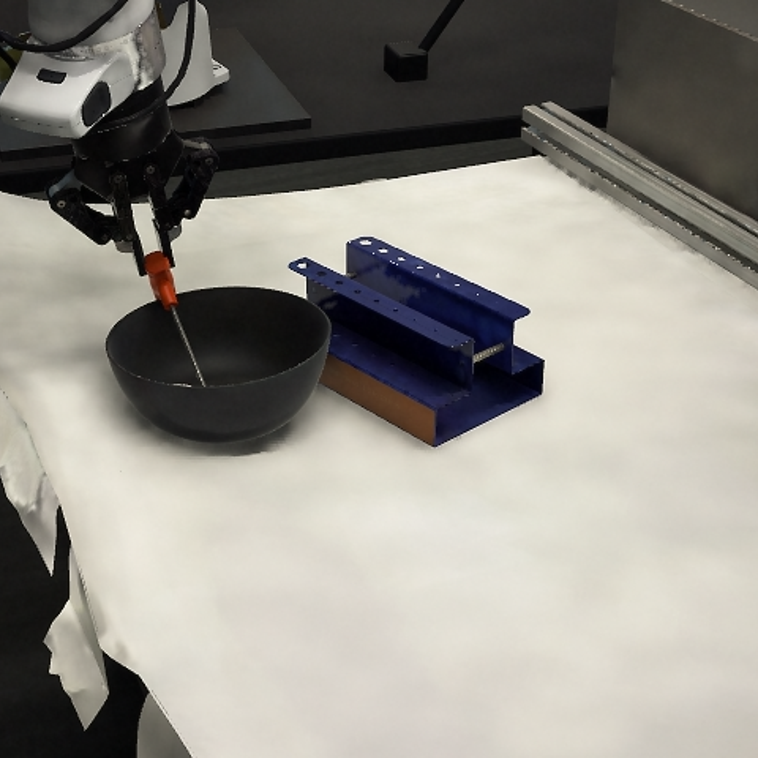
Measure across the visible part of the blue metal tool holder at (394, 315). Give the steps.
True size: about 13.5 cm
Edge pixels: (375, 415), (443, 268)
Apparent size = sqrt((443 - 375)^2 + (415 - 268)^2) = 162 px
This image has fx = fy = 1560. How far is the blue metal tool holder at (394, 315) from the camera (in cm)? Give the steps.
Distance from the camera = focal length * true size / apparent size = 1560 * 13.5 / 162 = 130.0 cm
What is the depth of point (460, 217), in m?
1.548
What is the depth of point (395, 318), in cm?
117.9
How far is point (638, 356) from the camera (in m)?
1.296
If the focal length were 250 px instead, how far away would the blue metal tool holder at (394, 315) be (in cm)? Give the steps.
Distance from the camera = focal length * true size / apparent size = 250 * 13.5 / 162 = 20.8 cm
